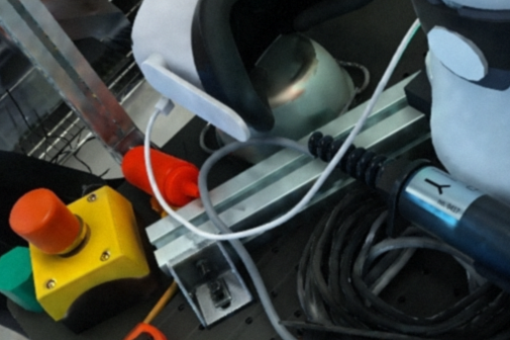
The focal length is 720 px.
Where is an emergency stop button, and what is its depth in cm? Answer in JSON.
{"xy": [110, 252], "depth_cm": 51.6}
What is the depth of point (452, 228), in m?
0.413
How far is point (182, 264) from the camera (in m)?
0.497
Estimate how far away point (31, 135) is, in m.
1.857
